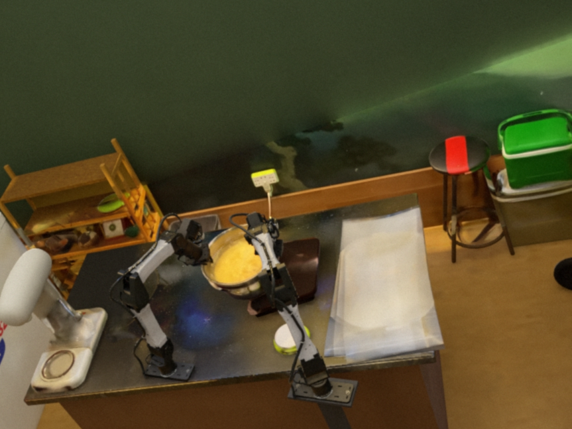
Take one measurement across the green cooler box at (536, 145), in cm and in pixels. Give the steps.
True span ≈ 36.2 cm
Endpoints: (532, 112), (542, 184)
Span in the image = √((542 - 532)² + (184 - 112)²) = 73 px
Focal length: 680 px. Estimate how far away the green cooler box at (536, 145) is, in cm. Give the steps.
Distance = focal length · true span / span in the image = 680 · 36.2 / 73 = 337.2 cm
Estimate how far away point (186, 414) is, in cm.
276.2
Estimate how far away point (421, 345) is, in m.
2.23
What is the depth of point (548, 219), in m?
3.45
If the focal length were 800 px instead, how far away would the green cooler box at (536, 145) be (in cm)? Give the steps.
Distance = focal length · true span / span in the image = 800 · 36.2 / 73 = 396.7 cm
